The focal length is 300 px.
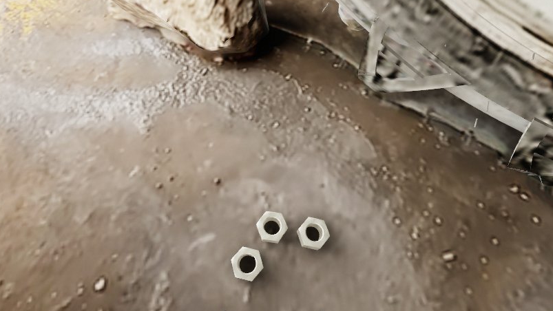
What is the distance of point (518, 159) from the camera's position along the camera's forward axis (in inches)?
9.35

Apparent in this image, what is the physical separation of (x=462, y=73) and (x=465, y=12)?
1.63 inches

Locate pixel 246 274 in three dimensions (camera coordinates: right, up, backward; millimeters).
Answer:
(-20, -79, -200)

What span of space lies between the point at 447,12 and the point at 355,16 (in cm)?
6.1

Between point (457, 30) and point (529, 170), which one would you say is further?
point (529, 170)

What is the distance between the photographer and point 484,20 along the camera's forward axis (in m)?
0.176

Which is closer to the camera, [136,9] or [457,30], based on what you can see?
[457,30]

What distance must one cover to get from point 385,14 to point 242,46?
0.129 meters

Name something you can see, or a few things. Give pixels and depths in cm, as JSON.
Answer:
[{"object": "lug nut", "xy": [264, 236], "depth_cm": 21.0}, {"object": "grey tractor wheel", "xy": [503, 73], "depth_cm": 19.0}]

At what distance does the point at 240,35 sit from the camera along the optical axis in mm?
253

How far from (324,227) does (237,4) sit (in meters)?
0.194

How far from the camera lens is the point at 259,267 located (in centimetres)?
20.2

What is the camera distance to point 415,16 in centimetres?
18.6

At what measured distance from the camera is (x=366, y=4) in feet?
0.634

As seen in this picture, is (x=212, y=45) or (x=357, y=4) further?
(x=212, y=45)

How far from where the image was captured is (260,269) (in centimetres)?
20.2

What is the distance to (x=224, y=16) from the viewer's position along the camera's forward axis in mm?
246

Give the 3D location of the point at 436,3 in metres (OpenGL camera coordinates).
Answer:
(0.097, 0.093, -0.177)
